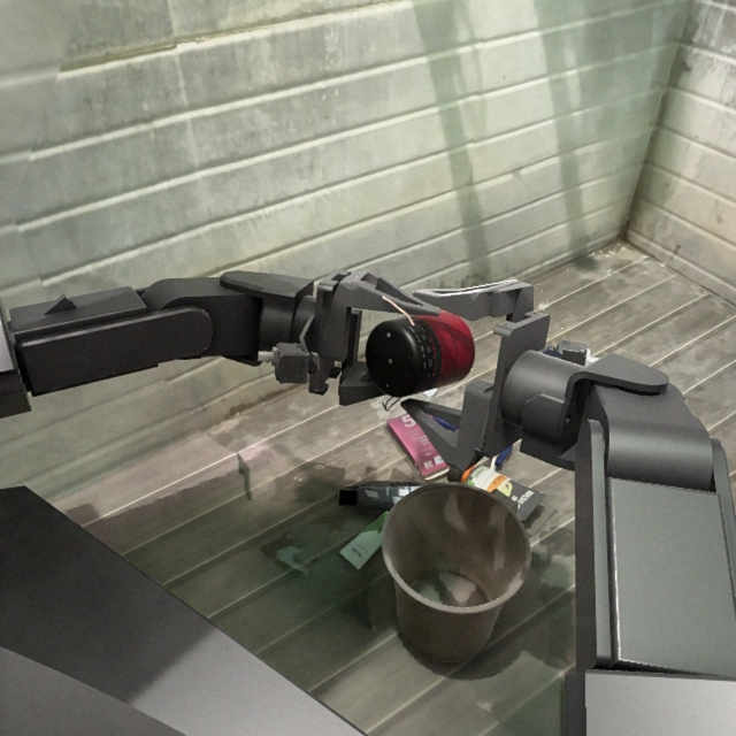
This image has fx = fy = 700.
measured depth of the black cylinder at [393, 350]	56.9 cm.
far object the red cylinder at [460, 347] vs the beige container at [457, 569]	The beige container.
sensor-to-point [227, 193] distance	76.5 cm.
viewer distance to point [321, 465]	91.6 cm.
